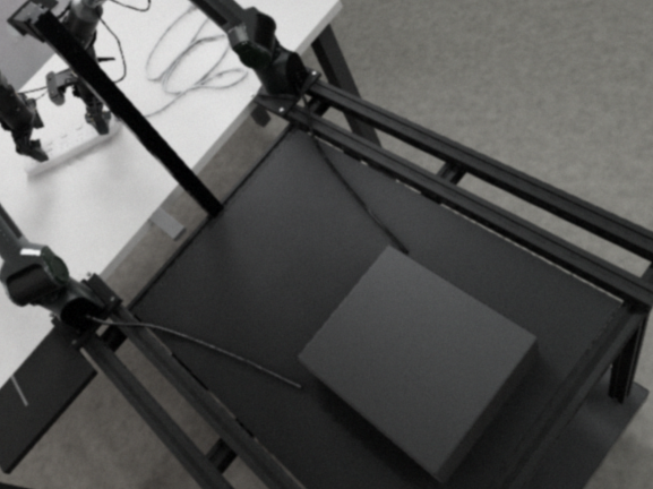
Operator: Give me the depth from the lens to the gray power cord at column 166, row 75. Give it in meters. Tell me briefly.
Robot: 1.46 m or so.
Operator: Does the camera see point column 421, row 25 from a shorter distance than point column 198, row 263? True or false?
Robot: false
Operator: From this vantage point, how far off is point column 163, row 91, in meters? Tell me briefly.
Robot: About 1.45 m from the camera.
